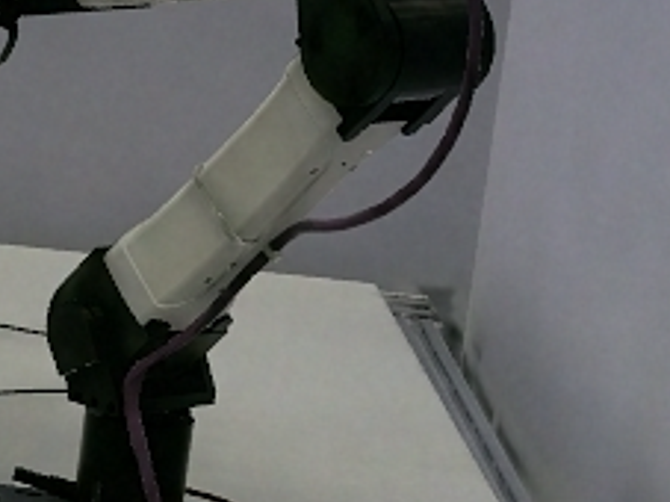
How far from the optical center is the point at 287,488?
4.144 meters

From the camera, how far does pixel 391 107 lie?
3841mm

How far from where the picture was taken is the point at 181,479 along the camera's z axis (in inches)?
155.87

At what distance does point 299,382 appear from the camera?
4.421 metres

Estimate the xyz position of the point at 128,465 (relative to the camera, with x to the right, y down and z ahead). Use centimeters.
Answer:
(-11.6, 12.0, 393.9)

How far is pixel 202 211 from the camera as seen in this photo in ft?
12.761

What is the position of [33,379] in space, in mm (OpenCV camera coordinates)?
(-185, 79, 4331)

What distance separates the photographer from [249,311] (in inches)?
181.25

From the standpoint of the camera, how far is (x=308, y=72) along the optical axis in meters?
3.802

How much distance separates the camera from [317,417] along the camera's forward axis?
4.332 metres

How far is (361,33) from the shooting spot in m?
3.775
